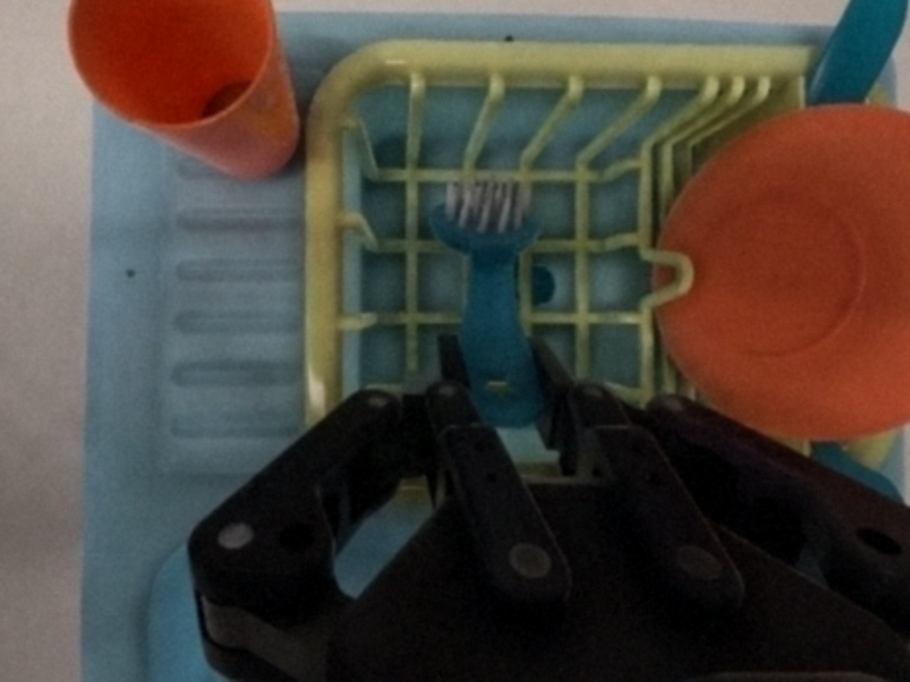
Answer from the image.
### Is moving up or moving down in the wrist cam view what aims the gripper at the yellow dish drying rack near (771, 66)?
up

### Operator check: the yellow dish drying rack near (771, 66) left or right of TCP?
right

